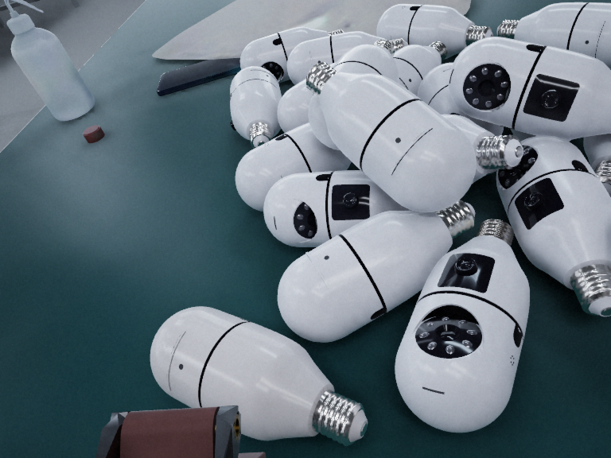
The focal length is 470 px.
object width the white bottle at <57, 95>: 0.07 metres
